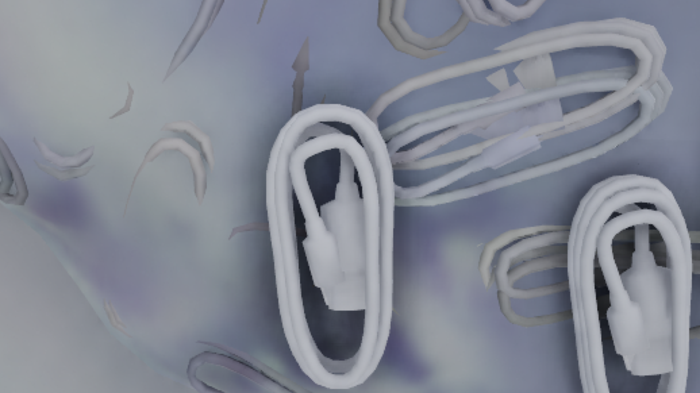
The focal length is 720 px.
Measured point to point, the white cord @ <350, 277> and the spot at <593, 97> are 7.0 cm apart.
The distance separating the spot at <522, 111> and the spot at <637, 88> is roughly 2.5 cm.
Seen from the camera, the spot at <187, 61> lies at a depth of 16.9 cm.
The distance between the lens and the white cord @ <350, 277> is 17.3 cm.
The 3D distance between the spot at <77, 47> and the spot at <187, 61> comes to 2.6 cm.
